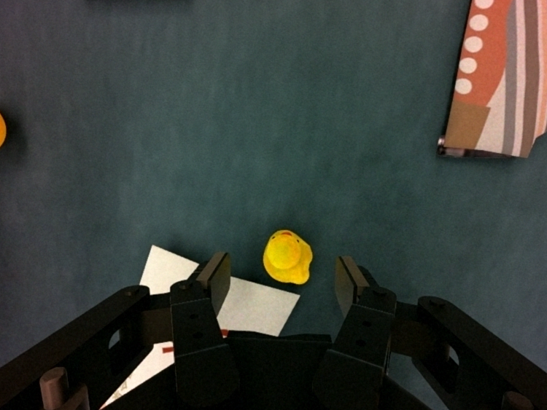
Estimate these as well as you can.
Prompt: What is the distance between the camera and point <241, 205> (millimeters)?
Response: The depth is 208 mm.

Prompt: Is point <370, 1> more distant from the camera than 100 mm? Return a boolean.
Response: True

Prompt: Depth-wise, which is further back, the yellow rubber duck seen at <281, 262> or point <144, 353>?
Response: The yellow rubber duck seen at <281, 262> sits farther back.

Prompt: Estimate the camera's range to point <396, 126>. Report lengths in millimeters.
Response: That's 192 mm.

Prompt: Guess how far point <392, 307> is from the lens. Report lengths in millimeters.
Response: About 95 mm.

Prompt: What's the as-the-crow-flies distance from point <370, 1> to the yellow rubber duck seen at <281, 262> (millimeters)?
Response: My estimate is 179 mm.

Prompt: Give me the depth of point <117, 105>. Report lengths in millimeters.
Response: 199 mm, roughly.

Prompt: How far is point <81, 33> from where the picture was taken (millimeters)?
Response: Approximately 191 mm.

